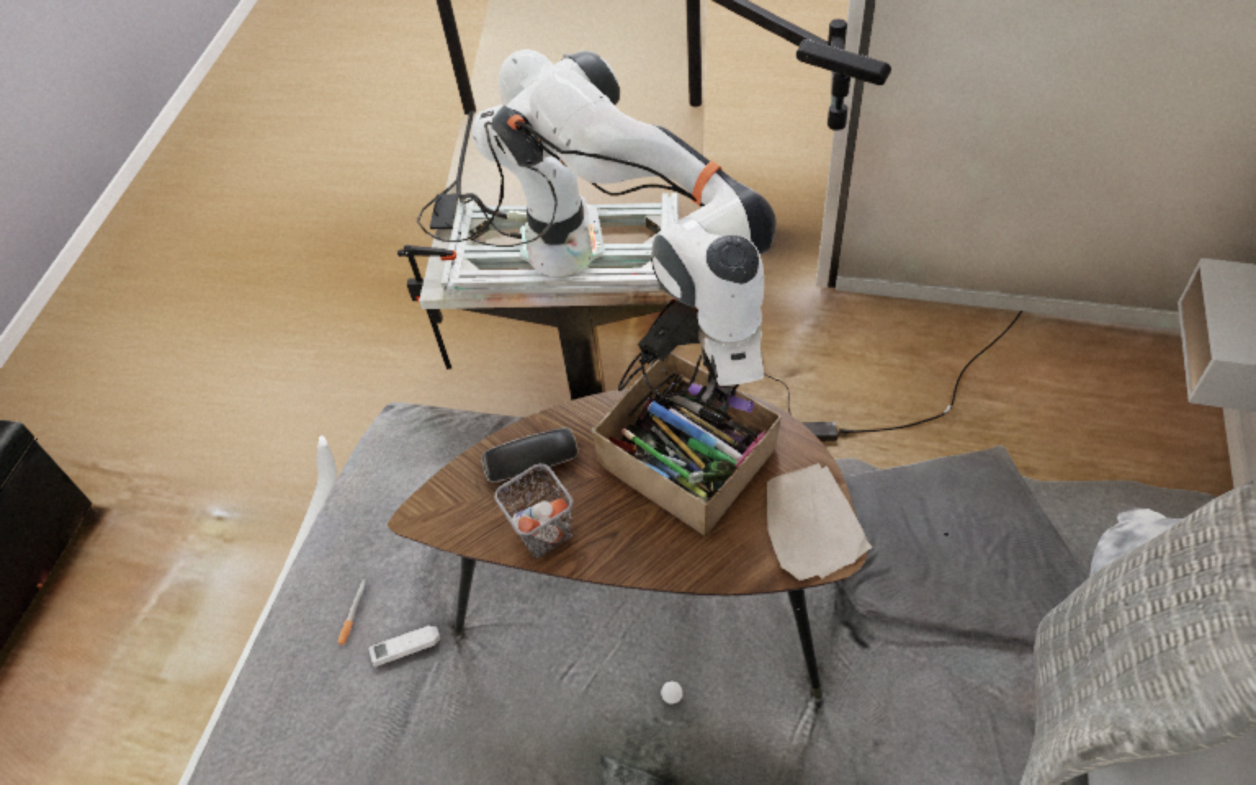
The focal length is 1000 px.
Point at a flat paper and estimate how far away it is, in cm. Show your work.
Location: (821, 542)
Edge pixels: (785, 474), (833, 572)
Size in the image = √((833 − 785)² + (572 − 474)²) = 109 px
True size ≈ 18.3 cm
Distance from the camera = focal length × true size / size in the image = 1000 × 18.3 / 109 = 167.9 cm
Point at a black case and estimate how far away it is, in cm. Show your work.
Location: (560, 440)
Edge pixels: (484, 467), (575, 439)
Size in the image = √((575 − 484)² + (467 − 439)²) = 95 px
True size ≈ 15.8 cm
Distance from the camera = focal length × true size / size in the image = 1000 × 15.8 / 95 = 166.3 cm
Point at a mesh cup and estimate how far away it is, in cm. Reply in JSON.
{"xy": [535, 550], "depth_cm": 159.6}
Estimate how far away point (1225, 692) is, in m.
1.381
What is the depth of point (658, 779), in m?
1.793
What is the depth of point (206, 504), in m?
2.791
